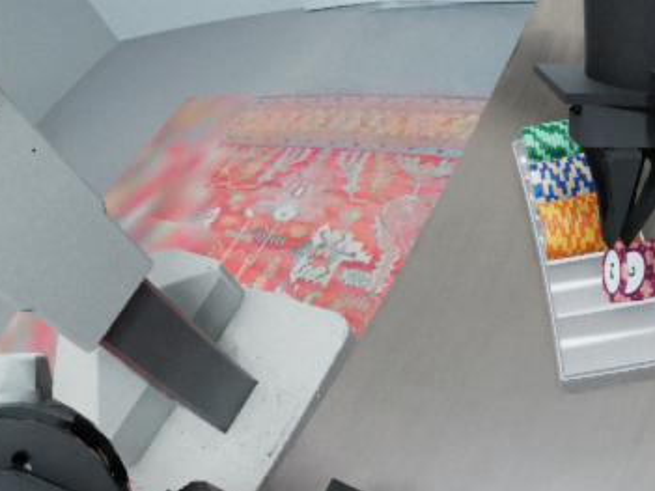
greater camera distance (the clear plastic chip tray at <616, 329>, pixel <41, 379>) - The clear plastic chip tray at <616, 329>.
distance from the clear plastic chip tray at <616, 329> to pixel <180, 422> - 35 inches.
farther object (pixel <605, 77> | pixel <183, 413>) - Pixel <183, 413>.
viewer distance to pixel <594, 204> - 12 inches.
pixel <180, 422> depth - 39 inches.
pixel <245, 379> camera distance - 37 inches.
